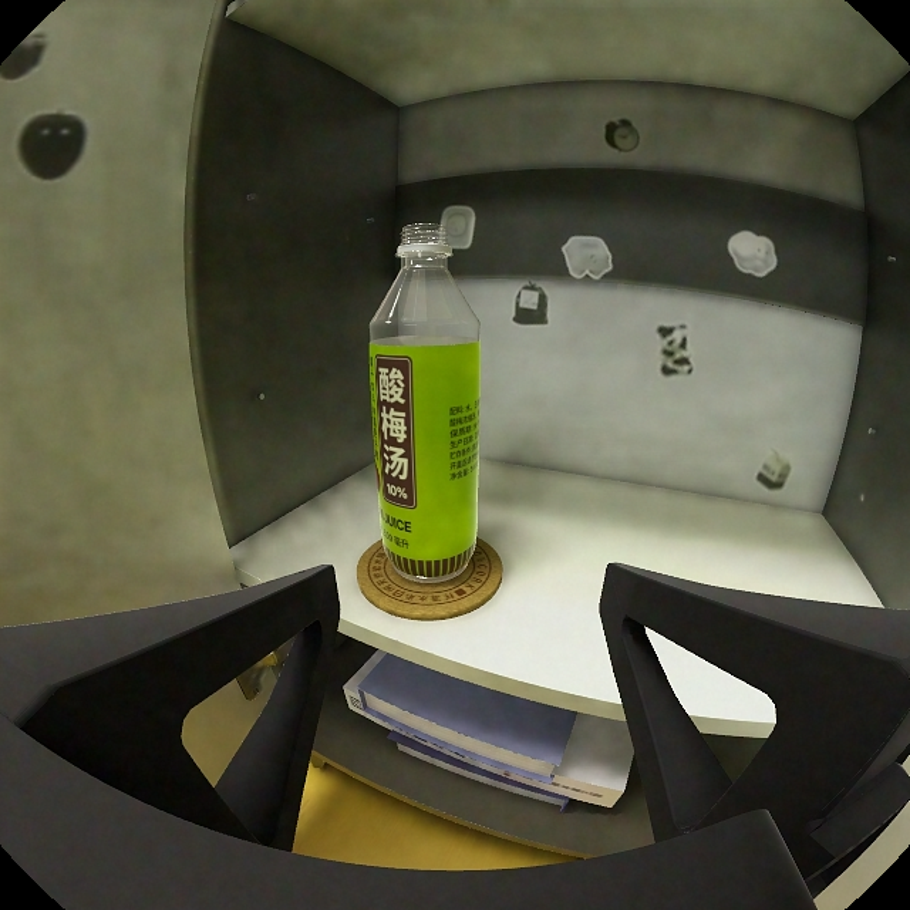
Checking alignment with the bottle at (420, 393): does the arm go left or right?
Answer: From the hand's current position, the bottle at (420, 393) is to the left.
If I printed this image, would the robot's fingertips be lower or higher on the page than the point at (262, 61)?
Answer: In the image, the robot's fingertips appear lower than the point at (262, 61).
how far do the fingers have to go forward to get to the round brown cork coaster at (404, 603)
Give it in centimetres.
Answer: Depth-wise, along the approach, the round brown cork coaster at (404, 603) lies in front of the fingers by 12.1 cm.
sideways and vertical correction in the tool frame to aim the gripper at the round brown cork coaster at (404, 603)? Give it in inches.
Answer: To center the round brown cork coaster at (404, 603) on the tool axis, the gripper moves 1.3 in to the left and 3.7 in down.
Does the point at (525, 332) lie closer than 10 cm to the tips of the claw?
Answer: no
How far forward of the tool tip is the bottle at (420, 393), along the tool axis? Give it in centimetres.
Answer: Looking down the gripper's axis, the fingertips are behind the bottle at (420, 393) by 12.4 cm.
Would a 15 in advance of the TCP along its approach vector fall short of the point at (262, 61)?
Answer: no
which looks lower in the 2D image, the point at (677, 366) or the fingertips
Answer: In the 2D image, the fingertips appear lower than the point at (677, 366).
